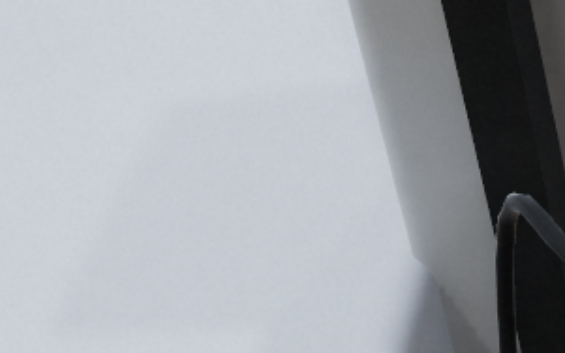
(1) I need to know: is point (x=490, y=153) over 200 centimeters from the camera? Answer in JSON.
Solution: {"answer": false}
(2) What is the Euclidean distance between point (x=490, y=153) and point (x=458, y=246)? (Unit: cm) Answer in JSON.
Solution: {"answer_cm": 8}
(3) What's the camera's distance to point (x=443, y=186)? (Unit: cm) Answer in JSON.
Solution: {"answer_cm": 92}
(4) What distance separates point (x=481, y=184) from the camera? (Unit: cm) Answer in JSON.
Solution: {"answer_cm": 91}
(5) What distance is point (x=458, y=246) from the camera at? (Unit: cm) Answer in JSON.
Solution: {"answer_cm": 93}
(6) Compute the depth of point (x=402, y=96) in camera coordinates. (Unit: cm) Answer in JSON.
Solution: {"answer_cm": 90}
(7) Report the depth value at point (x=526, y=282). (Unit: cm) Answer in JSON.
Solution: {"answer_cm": 89}
